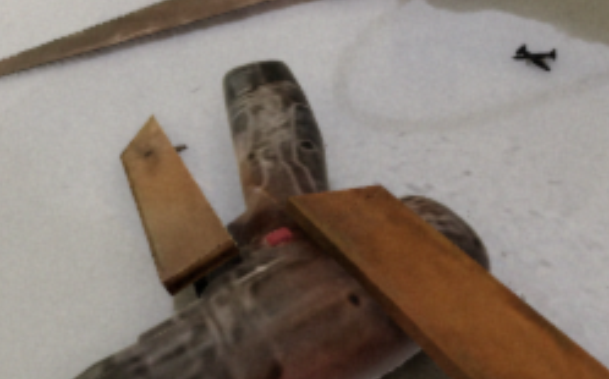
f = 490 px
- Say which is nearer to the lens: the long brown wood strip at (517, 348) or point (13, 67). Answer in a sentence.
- Checking the long brown wood strip at (517, 348) against point (13, 67), the one with less depth is the long brown wood strip at (517, 348).
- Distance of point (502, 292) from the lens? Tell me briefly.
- From the lens, point (502, 292) is about 0.186 m away.
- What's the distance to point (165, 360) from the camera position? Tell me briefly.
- The image puts point (165, 360) at a depth of 0.172 m.
